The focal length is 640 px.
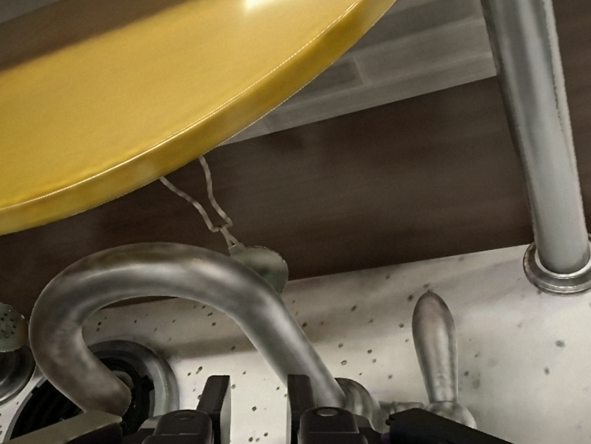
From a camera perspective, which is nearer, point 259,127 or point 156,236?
point 259,127

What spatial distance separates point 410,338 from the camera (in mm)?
385

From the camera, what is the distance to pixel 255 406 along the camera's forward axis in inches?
15.51

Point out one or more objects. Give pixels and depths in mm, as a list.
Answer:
- tap lever (429, 326): 315 mm
- tap spout (83, 388): 256 mm
- hanging metal utensil (269, 263): 356 mm

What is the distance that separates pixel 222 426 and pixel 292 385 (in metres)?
0.025

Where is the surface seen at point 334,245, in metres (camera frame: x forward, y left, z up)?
(0.416, -0.025, -0.015)

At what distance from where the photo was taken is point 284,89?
165 millimetres

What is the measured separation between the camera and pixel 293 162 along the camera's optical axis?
1.193 ft

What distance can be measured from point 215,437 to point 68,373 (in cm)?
12.4

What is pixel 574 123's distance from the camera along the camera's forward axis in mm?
324

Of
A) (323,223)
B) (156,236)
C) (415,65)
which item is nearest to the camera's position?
(415,65)

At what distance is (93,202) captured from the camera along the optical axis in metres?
0.168

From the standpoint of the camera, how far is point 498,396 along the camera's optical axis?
13.49 inches

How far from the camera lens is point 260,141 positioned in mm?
354

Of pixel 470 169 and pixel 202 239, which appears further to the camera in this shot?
pixel 202 239

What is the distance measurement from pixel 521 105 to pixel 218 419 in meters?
0.202

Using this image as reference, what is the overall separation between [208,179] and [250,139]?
2.22 inches

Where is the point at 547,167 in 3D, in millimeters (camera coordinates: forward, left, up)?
(306, -118, 26)
